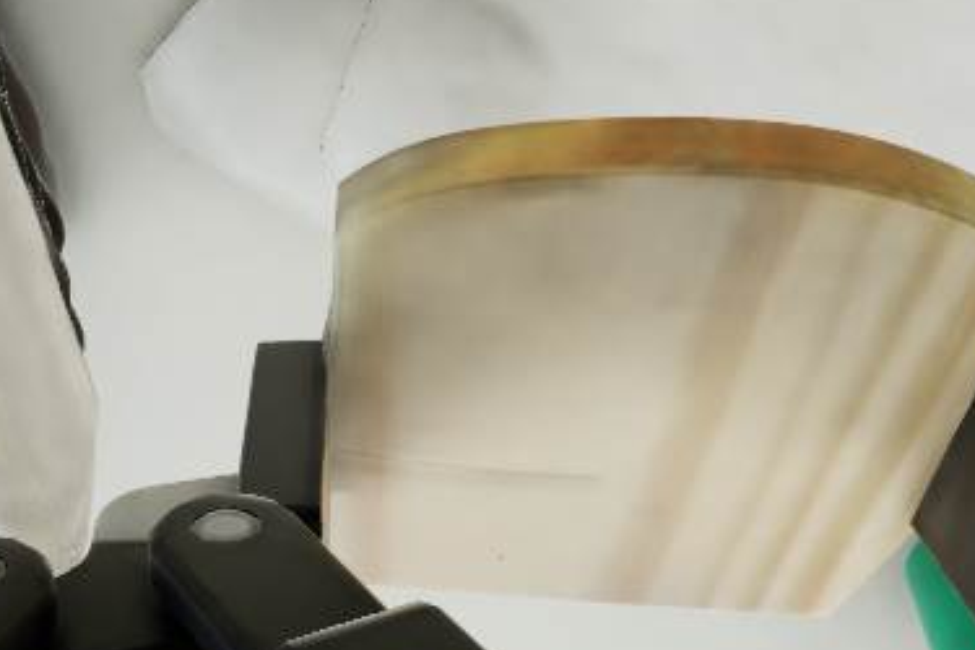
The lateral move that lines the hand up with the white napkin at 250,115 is 43 mm to the left.
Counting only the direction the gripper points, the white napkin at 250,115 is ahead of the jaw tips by 124 mm.
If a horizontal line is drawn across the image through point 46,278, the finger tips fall below it.
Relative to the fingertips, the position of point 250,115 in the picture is higher.
